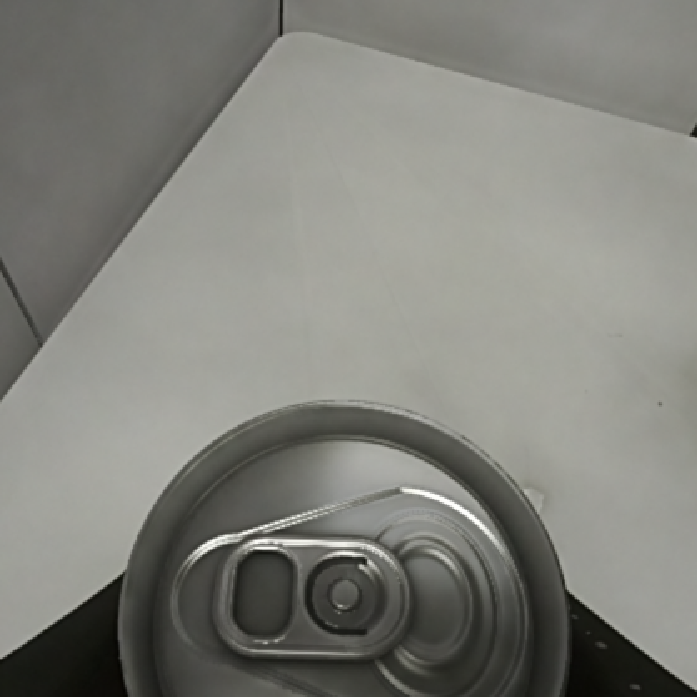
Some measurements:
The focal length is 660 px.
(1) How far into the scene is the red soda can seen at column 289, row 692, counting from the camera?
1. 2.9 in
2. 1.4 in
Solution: 1. 2.9 in
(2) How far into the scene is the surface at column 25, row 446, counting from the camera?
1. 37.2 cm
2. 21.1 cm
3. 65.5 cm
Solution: 1. 37.2 cm
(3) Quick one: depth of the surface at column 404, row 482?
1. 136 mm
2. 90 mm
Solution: 2. 90 mm
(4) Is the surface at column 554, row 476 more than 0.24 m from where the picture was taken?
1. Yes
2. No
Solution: 1. Yes
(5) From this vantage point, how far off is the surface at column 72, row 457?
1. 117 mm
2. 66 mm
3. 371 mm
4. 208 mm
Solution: 3. 371 mm
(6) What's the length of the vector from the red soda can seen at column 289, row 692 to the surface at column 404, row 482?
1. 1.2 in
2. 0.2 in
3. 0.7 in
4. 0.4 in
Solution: 1. 1.2 in
